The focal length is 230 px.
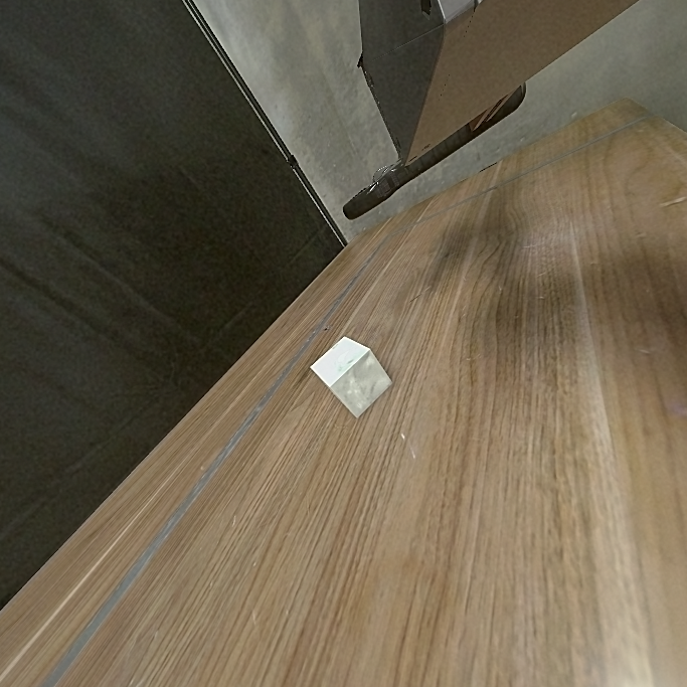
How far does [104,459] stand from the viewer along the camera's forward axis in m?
0.41

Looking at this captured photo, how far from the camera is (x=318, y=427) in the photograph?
0.25m

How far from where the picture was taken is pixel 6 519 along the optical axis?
33.2cm

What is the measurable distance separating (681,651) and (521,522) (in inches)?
1.92

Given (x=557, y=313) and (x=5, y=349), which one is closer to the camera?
(x=557, y=313)

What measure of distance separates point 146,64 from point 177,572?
37.68 inches

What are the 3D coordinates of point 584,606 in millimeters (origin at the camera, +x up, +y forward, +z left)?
(-107, 93, -97)

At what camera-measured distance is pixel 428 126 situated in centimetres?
9.0

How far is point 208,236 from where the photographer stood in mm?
590

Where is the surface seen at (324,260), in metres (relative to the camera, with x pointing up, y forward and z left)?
(0.313, 0.900, 0.078)

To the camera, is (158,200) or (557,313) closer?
(557,313)

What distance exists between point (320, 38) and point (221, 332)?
0.84 meters

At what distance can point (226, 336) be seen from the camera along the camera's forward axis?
1.928 ft

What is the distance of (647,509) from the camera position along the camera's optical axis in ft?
0.34

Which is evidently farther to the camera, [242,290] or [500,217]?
[242,290]

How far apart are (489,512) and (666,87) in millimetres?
879

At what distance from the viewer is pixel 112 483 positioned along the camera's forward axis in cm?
41.7

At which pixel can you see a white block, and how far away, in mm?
(350, 364), 215 mm
